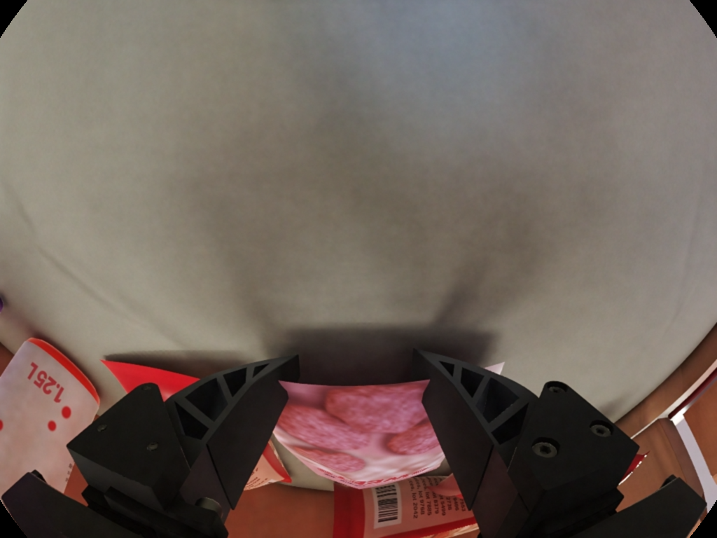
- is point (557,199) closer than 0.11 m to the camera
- yes
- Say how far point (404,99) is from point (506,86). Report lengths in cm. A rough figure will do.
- Roughly 3 cm in a straight line.
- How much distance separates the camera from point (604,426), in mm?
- It's about 40 mm away.
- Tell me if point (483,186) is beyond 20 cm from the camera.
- no
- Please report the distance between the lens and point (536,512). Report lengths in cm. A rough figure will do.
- Estimated at 3 cm.
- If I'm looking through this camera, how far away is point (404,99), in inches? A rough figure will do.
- It's 3 in away.
